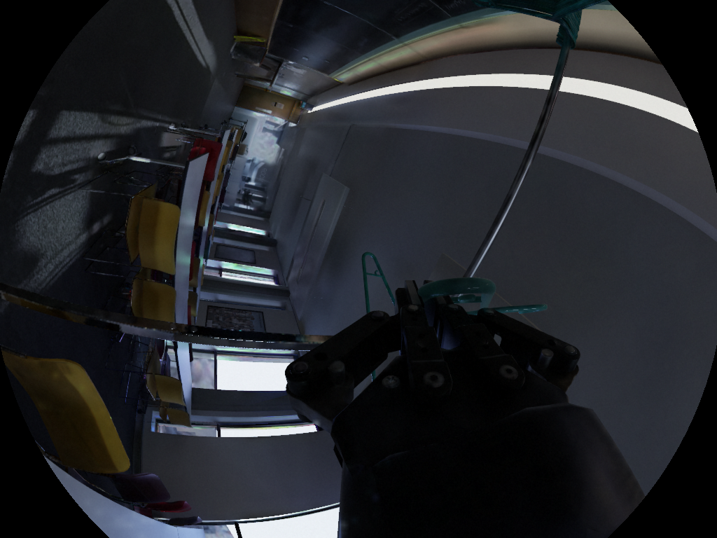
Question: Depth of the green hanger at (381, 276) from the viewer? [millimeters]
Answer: 636 millimeters

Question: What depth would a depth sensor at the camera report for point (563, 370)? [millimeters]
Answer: 76 millimeters

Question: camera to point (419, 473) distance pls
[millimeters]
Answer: 33 millimeters

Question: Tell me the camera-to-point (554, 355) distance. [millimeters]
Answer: 80 millimeters

